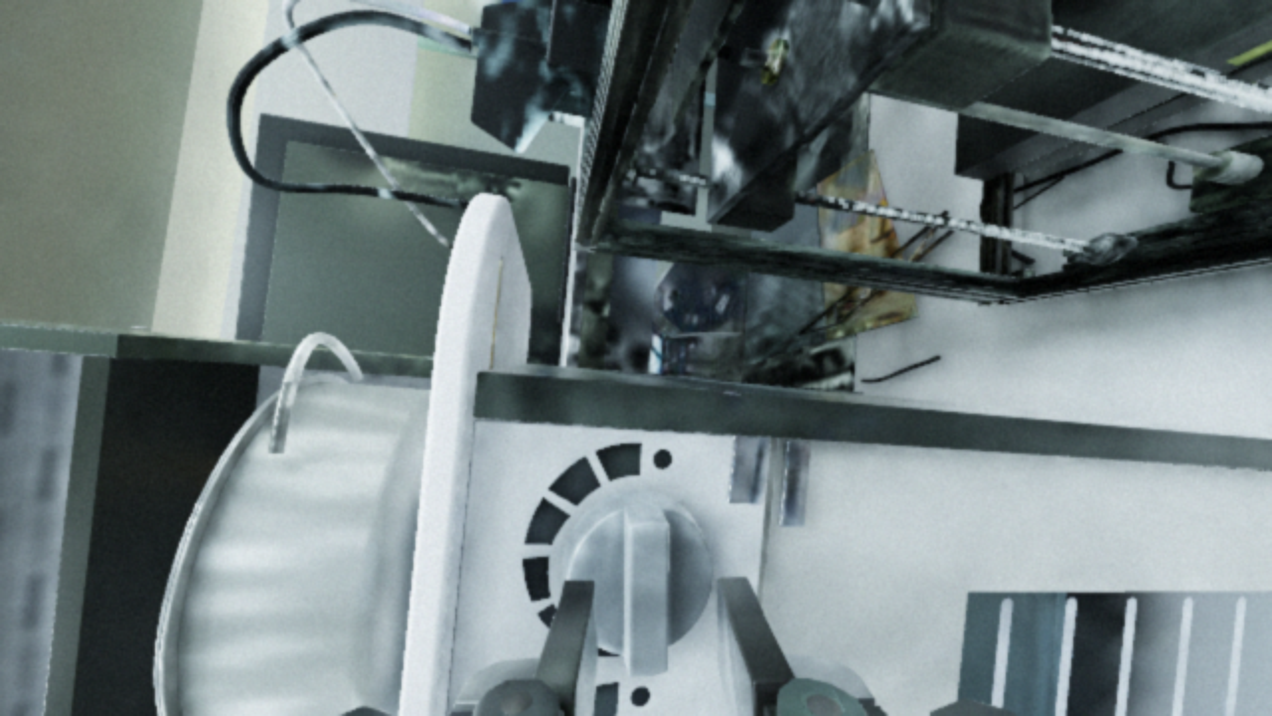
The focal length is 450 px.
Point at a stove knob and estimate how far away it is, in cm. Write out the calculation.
Location: (658, 595)
Edge pixels: (601, 501), (679, 640)
Span in the image = √((679 - 601)² + (640 - 501)²) = 159 px
Physical span ≈ 4.3 cm
Depth = focal length × physical span / span in the image = 450 × 4.3 / 159 = 12.2 cm
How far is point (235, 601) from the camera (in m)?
0.110
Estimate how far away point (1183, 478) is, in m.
0.179
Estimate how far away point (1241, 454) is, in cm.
17.3
